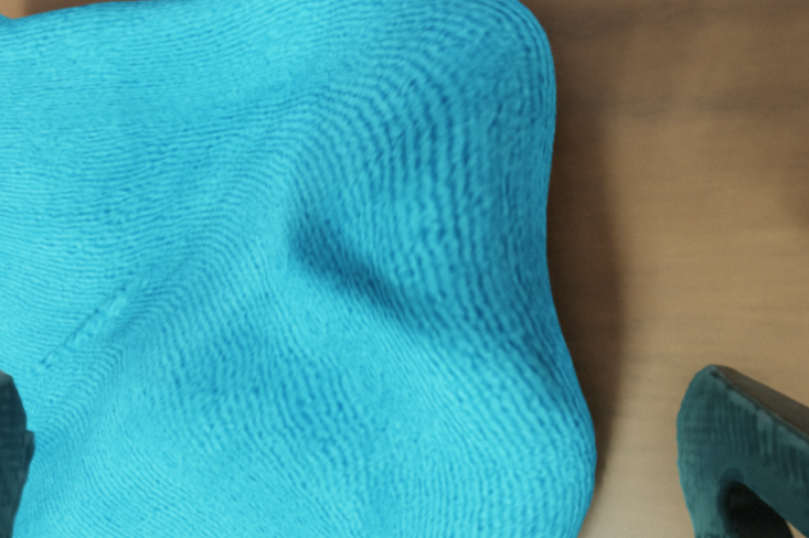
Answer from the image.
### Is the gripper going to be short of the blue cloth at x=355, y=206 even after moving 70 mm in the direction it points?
nope

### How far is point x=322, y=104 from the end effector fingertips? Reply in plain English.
Around 67 mm, I'd say.

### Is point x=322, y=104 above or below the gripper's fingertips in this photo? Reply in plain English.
In the photo, point x=322, y=104 is above the gripper's fingertips.

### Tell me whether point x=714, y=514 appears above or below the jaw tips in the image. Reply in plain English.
In the image, point x=714, y=514 is below the jaw tips.

